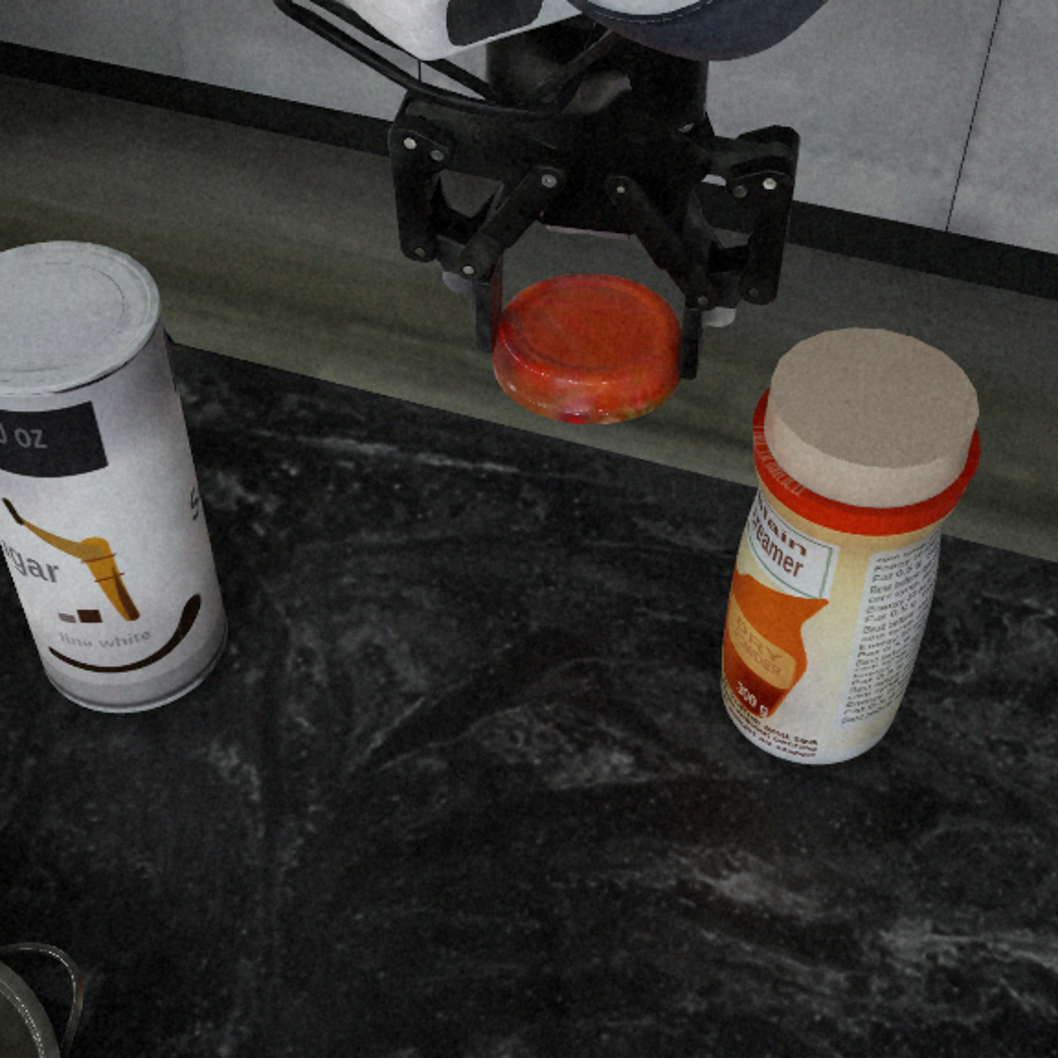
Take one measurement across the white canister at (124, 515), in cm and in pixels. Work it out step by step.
Physical span ≈ 7.4 cm
Edge pixels: (1, 547), (199, 496)
Span in the image = √((199 - 1)² + (547 - 496)²) = 204 px
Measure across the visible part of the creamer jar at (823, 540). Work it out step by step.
Physical span ≈ 7.0 cm
Edge pixels: (748, 516), (936, 576)
Span in the image = √((936 - 748)² + (576 - 516)²) = 197 px
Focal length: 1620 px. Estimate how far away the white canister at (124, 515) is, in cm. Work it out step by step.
Depth = focal length × physical span / span in the image = 1620 × 7.4 / 204 = 58.8 cm
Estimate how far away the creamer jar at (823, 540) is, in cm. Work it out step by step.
Depth = focal length × physical span / span in the image = 1620 × 7.0 / 197 = 57.6 cm
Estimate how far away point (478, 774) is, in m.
0.638
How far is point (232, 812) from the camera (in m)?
0.624
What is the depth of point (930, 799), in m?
0.632
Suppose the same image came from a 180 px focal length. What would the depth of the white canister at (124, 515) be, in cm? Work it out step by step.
Depth = focal length × physical span / span in the image = 180 × 7.4 / 204 = 6.5 cm
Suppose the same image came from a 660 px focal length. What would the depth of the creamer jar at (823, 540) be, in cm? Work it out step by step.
Depth = focal length × physical span / span in the image = 660 × 7.0 / 197 = 23.5 cm
